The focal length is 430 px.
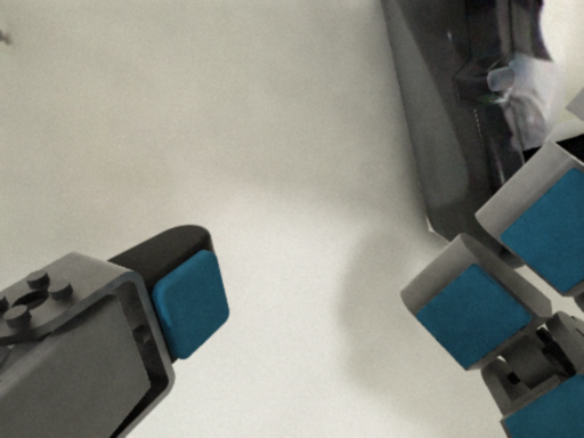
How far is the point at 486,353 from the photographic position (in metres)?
0.11

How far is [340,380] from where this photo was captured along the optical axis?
21.3cm

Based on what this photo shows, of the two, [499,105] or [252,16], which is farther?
[252,16]

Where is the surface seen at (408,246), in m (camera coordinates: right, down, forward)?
(0.058, 0.014, 0.211)

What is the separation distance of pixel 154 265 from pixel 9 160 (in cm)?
12.7

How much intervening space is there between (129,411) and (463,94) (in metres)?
0.15

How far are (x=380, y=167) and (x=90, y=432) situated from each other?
0.529 ft

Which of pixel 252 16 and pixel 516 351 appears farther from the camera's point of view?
pixel 252 16

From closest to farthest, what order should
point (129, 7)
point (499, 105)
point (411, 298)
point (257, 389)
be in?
point (411, 298), point (499, 105), point (129, 7), point (257, 389)

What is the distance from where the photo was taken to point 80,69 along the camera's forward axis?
18.1 cm

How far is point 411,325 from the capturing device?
21.6cm

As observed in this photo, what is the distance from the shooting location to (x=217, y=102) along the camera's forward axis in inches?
7.51

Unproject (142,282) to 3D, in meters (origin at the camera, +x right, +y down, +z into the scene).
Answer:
(-0.031, 0.013, 0.089)

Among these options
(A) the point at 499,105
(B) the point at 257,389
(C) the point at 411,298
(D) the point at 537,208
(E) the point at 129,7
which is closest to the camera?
(D) the point at 537,208

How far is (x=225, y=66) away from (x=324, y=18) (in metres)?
0.05

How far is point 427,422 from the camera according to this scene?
0.731 ft

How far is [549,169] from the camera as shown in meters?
0.10

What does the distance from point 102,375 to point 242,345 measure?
0.12 meters

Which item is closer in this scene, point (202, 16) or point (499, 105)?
point (499, 105)

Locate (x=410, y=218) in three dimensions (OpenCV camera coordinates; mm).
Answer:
(58, 0, 210)

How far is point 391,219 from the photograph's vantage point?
209 millimetres

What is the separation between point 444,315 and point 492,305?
0.01 meters

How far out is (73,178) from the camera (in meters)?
0.18
